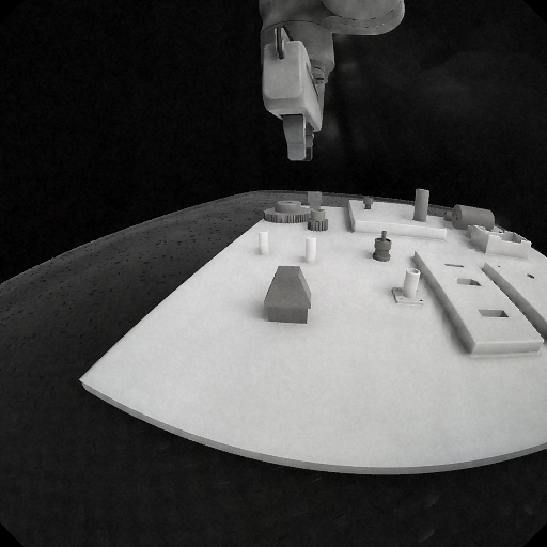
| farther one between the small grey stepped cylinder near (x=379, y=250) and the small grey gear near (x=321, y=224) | small grey gear |
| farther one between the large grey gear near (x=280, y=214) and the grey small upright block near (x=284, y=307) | large grey gear |
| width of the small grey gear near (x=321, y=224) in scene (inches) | 0.9 |
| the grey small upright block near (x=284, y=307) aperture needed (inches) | 0.8 |
